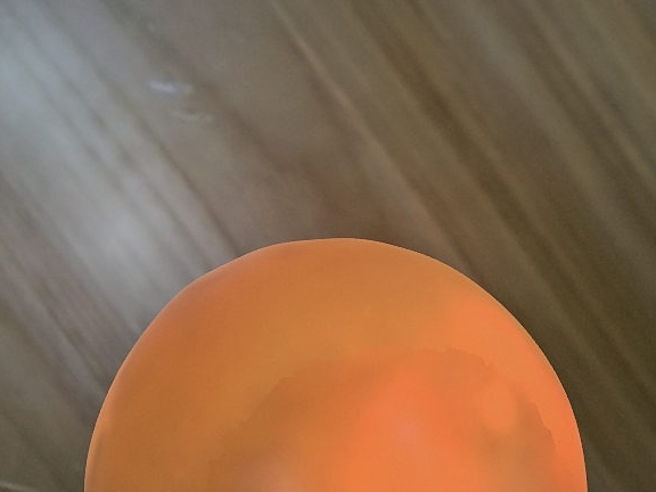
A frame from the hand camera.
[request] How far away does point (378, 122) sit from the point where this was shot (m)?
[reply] 0.158 m
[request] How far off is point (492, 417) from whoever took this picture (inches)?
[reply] 3.7 in
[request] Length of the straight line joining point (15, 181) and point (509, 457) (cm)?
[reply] 11.6 cm
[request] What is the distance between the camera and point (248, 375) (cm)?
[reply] 9.4 cm
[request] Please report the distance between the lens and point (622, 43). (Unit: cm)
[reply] 15.7 cm
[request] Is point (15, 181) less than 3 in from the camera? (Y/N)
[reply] N
